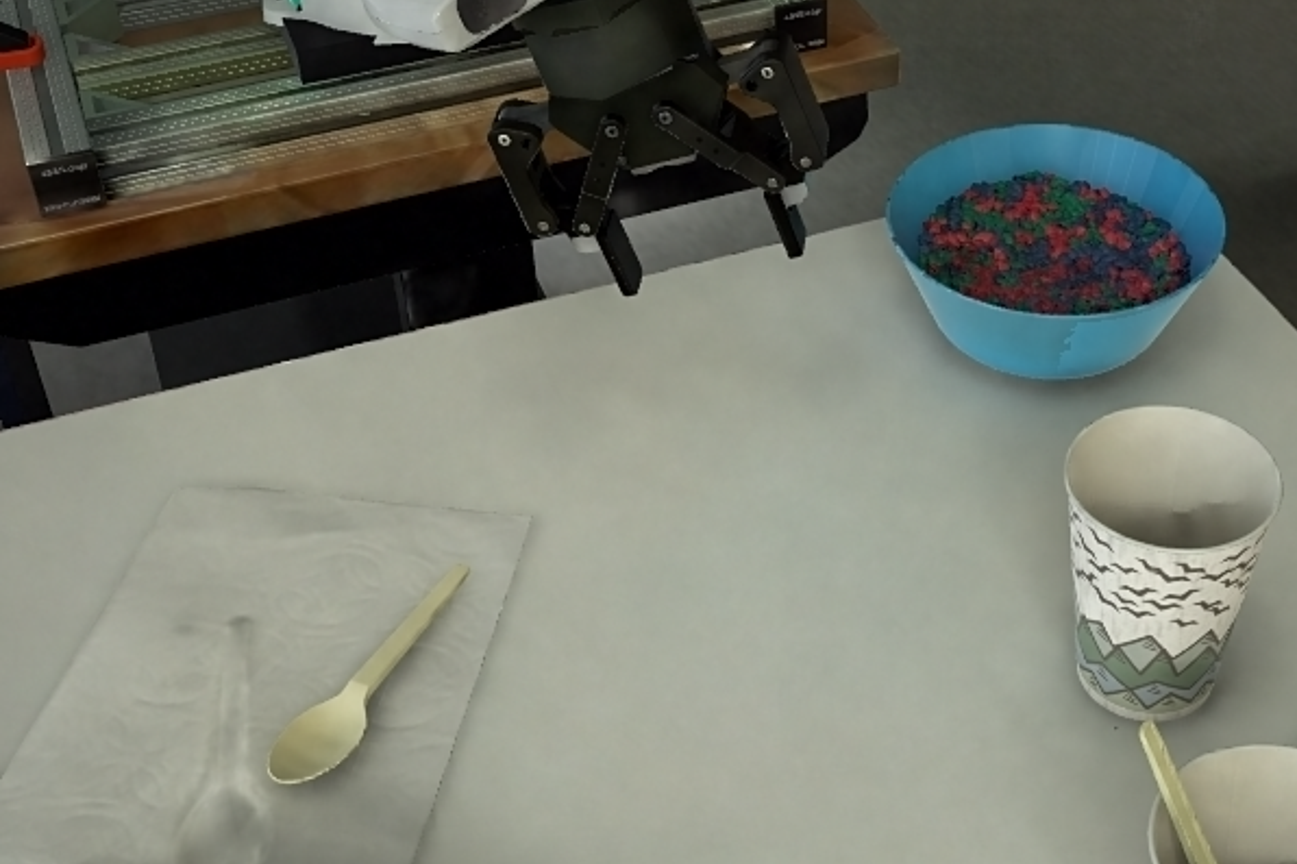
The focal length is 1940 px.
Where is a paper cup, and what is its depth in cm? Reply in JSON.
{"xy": [1180, 492], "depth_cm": 83.5}
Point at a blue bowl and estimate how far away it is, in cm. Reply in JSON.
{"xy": [1119, 175], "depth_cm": 107.3}
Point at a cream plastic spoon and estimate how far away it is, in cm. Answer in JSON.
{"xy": [323, 732], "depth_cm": 82.0}
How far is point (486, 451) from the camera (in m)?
0.967
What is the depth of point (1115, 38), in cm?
280.7
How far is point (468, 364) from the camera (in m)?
1.021
